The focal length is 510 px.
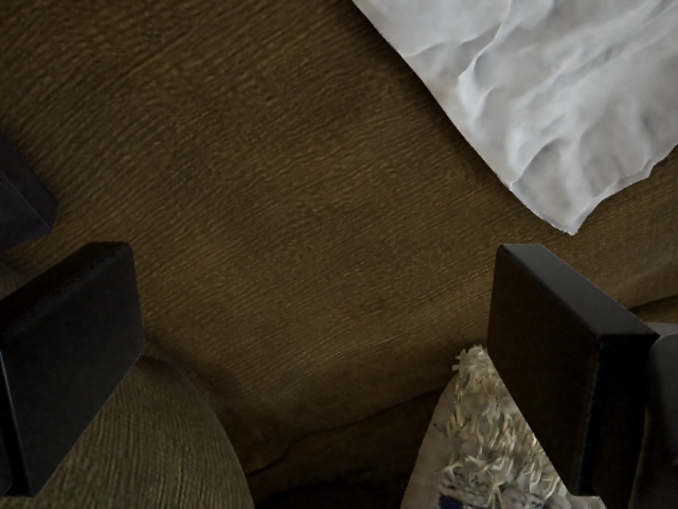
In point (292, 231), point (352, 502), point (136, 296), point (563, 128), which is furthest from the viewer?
point (352, 502)

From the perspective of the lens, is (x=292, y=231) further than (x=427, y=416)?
No

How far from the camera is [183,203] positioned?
10.23 inches

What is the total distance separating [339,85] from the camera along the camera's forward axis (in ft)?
0.760

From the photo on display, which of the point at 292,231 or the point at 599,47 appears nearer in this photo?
the point at 599,47

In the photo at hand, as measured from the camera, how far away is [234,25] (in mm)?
205

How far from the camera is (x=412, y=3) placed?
192mm

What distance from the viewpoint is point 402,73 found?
231 millimetres

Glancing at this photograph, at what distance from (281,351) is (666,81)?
26.8 cm

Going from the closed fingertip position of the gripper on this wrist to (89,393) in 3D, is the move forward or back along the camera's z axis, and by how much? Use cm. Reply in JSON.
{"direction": "back", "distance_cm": 2.4}

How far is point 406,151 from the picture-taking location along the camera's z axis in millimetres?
257

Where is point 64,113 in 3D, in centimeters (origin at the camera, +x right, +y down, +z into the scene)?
(-11.9, -6.1, 22.1)

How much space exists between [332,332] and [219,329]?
0.074 meters

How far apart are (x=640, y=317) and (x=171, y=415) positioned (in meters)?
0.367

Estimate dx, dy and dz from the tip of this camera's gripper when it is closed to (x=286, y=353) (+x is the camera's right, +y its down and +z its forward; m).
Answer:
(-0.032, 0.061, 0.249)

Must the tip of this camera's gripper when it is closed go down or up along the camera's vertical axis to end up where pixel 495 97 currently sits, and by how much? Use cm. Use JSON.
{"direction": "up", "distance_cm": 7.7}

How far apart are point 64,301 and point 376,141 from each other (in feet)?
0.662

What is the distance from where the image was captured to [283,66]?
0.222 metres

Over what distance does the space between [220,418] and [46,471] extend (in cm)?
35.1

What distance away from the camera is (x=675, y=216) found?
0.323m

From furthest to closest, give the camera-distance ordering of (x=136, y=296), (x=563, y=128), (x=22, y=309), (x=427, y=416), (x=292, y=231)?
(x=427, y=416) > (x=292, y=231) > (x=563, y=128) > (x=136, y=296) > (x=22, y=309)

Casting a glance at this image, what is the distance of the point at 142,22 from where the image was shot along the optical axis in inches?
7.83

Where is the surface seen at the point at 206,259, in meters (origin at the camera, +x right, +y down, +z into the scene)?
(-0.074, 0.003, 0.286)

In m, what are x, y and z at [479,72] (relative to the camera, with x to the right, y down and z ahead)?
(0.061, -0.079, 0.222)

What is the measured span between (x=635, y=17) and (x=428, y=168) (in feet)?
0.356

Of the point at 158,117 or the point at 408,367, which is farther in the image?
the point at 408,367

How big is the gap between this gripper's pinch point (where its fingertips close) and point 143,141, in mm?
174
